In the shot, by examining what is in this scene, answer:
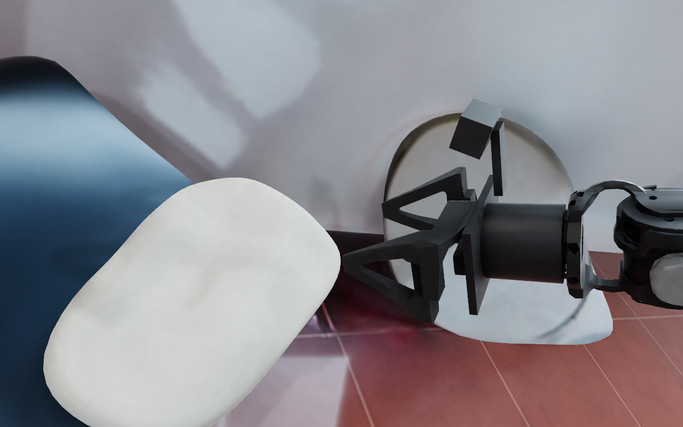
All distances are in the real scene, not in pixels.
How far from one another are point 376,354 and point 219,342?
72.0cm

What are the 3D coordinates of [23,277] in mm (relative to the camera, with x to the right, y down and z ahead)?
(-273, 55, 463)

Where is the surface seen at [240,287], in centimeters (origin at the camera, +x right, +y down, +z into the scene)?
(-9.0, 6.6, 48.2)

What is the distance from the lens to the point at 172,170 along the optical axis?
0.63 metres

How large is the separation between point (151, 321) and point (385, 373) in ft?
2.41

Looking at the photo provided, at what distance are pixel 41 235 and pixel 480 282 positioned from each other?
39.5 cm

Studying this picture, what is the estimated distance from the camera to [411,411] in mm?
1044

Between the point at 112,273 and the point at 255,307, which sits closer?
the point at 112,273

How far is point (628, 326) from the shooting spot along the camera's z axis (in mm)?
1712

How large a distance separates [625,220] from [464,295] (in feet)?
3.04

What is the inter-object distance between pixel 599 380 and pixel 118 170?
4.392ft

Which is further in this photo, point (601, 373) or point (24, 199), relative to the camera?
point (601, 373)

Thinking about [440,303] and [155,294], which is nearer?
[155,294]

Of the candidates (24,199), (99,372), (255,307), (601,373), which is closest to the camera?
(99,372)

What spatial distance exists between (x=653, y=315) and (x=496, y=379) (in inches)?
37.78

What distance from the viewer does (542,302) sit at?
1386mm

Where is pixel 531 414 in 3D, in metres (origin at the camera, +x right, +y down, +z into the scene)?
(0.424, 0.448, 1.205)

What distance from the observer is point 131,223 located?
0.56 meters

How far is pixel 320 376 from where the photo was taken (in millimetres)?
997

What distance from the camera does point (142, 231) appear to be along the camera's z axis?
0.48 metres

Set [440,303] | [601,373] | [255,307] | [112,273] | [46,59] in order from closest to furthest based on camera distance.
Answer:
[112,273], [255,307], [46,59], [440,303], [601,373]

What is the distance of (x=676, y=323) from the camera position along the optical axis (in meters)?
1.90

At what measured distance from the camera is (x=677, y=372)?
166.6 cm
